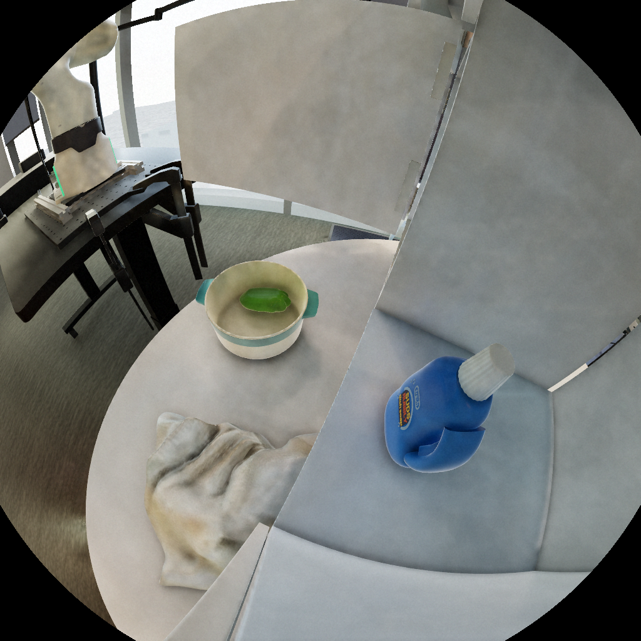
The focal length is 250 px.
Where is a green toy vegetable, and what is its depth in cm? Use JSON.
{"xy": [265, 297], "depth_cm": 33.1}
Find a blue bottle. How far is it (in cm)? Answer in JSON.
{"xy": [425, 404], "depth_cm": 13.8}
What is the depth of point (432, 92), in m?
0.10
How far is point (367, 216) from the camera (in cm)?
19.5
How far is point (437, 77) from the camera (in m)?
0.09
